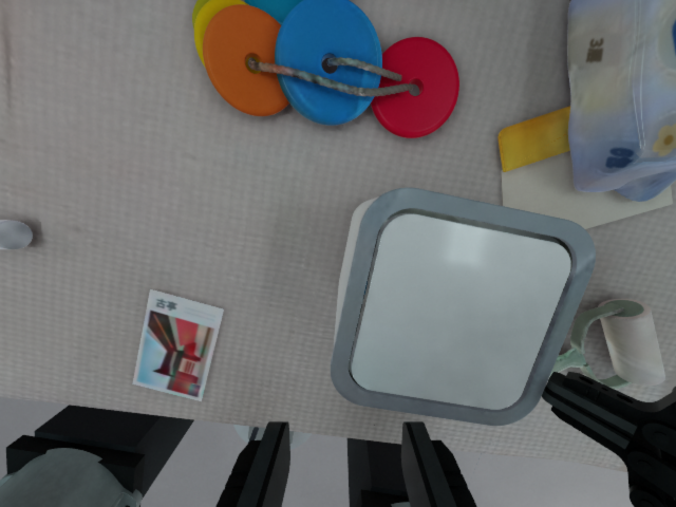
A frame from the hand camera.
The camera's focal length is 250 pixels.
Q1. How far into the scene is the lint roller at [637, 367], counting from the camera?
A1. 295 mm.

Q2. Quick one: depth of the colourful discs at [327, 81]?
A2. 235 mm.

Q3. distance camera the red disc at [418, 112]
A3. 263 mm.

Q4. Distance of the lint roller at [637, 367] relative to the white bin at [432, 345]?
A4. 354 mm.

